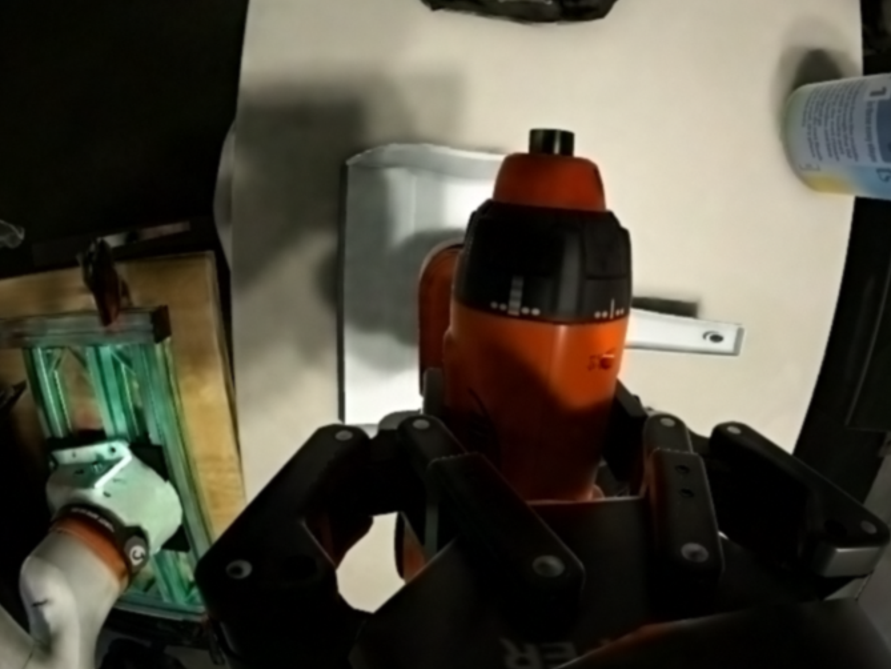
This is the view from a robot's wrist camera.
The wipes canister at [886, 125] lies ahead of the gripper tips, along the gripper axis, by 11.4 cm.
The horizontal and vertical correction to target the wipes canister at [886, 125] is 29.7 cm to the right and 14.6 cm up.
